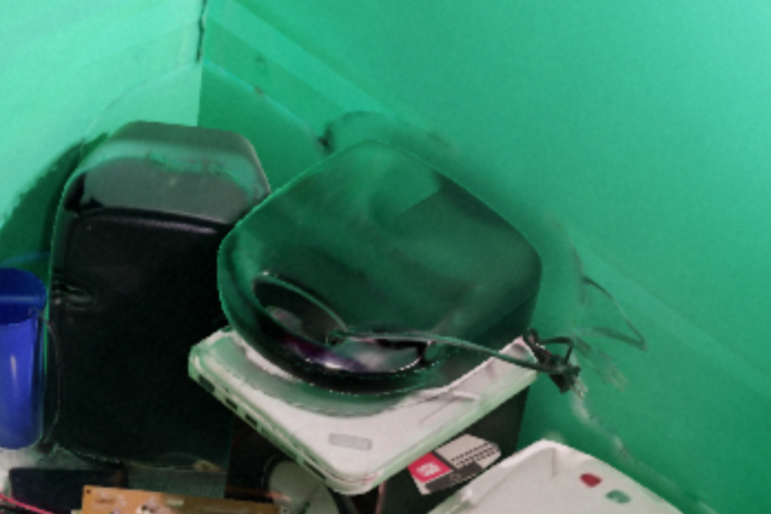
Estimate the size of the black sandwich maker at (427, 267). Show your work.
Actual size ≈ 25.5 cm
Edge pixels: (217, 264), (542, 270)
Size in pixels = √((542 - 217)² + (270 - 264)²) = 325 px
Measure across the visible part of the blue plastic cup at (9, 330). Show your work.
Actual size ≈ 16.5 cm
Edge pixels: (0, 268), (27, 447)
Size in pixels = √((27 - 0)² + (447 - 268)²) = 181 px
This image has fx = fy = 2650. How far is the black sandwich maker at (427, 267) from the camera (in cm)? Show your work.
Depth = focal length × actual size / size in pixels = 2650 × 25.5 / 325 = 207.9 cm
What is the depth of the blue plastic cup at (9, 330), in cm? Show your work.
Depth = focal length × actual size / size in pixels = 2650 × 16.5 / 181 = 241.6 cm
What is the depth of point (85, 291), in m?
2.226
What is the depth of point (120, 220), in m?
2.175
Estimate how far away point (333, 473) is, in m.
2.019
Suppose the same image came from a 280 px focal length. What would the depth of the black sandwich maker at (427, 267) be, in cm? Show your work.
Depth = focal length × actual size / size in pixels = 280 × 25.5 / 325 = 22.0 cm
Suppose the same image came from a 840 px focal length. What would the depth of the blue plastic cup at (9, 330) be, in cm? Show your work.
Depth = focal length × actual size / size in pixels = 840 × 16.5 / 181 = 76.6 cm
